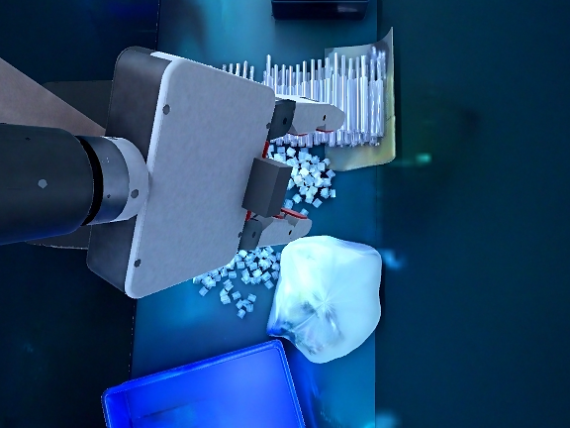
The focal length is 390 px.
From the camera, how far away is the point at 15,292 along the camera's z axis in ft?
4.362

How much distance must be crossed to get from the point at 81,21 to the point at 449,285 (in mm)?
1553

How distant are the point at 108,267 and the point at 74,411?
1338 mm

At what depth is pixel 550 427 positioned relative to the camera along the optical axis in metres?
0.611

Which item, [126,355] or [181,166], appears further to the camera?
[126,355]

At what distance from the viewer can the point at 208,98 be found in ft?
0.748

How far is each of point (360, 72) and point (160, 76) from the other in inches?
21.35

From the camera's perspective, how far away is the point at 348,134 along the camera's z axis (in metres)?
0.660

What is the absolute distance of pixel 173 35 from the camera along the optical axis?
2.353 ft

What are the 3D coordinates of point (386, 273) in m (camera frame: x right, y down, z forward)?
(0.166, 0.098, 0.652)

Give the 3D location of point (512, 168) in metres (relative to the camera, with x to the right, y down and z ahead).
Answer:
(0.375, -0.075, 0.664)

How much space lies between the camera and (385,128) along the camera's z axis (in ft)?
2.146

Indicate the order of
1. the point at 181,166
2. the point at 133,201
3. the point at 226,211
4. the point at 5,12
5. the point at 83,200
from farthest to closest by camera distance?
the point at 5,12 → the point at 226,211 → the point at 181,166 → the point at 133,201 → the point at 83,200

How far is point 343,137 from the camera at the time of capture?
0.663m

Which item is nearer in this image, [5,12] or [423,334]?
[423,334]

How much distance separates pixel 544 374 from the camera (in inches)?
24.46

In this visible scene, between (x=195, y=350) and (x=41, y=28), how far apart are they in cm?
145.5
